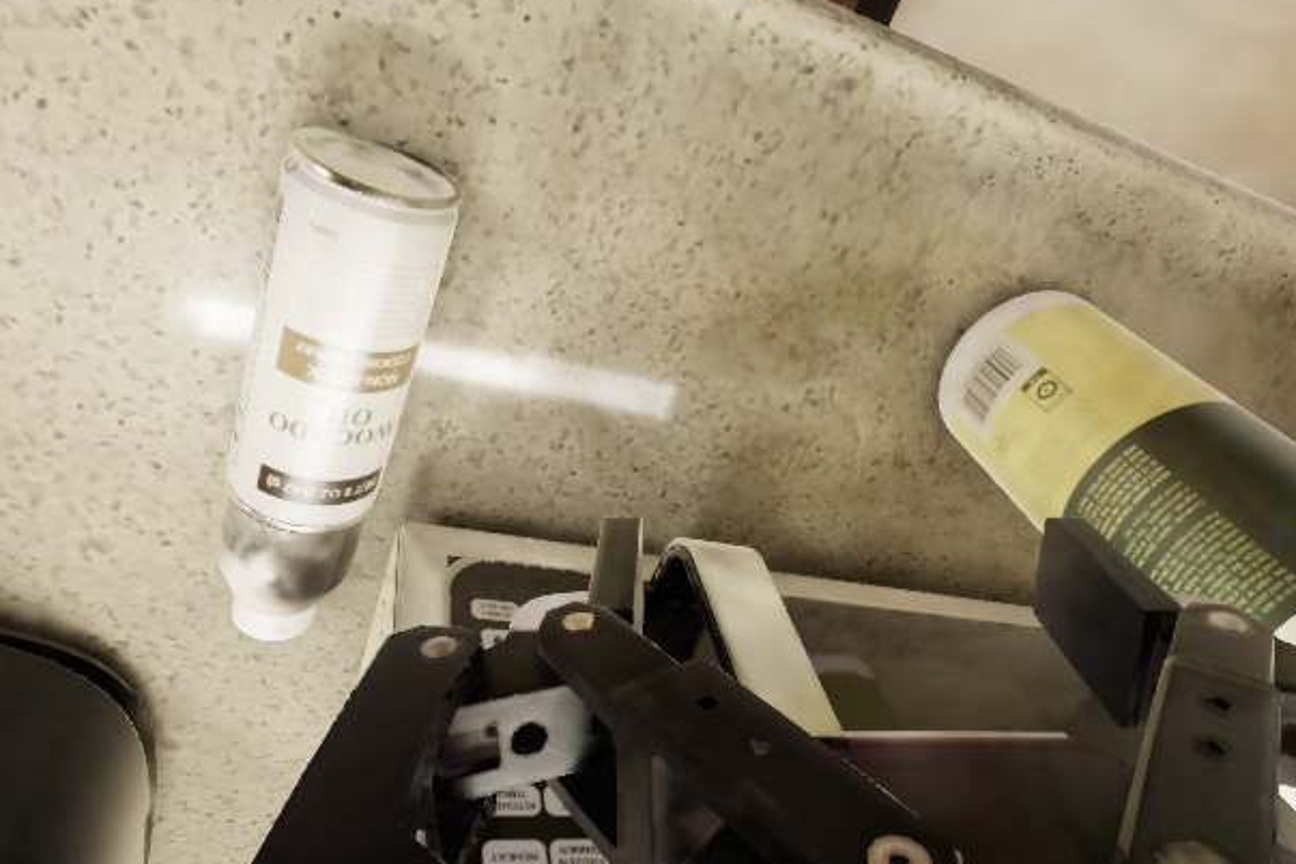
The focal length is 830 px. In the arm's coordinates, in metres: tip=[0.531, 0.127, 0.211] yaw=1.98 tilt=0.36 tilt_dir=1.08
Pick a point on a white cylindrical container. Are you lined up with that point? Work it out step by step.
White cylindrical container: at (342, 323)
Going straight down, the gripper lands at: (650, 231)
Error right in the image ≈ -0.107 m
Error up in the image ≈ -0.001 m
Image right, in the arm's axes = (cos(yaw), sin(yaw)) = (cos(1.98), sin(1.98)) = (-0.398, 0.917)
Image up, in the arm's axes = (-sin(yaw), cos(yaw)) = (-0.917, -0.398)
Move = error right × image right + error up × image up = -0.107 × (-0.398, 0.917) + (-0.001) × (-0.917, -0.398) = (0.044, -0.098) m
Target = tip + move = (0.531, 0.127) + (0.044, -0.098) = (0.575, 0.029) m
Length of the move = √(0.044² + (-0.098)²) = 0.107 m
Lined up (within 0.02 m)? 0.107 ≥ 0.02, so no
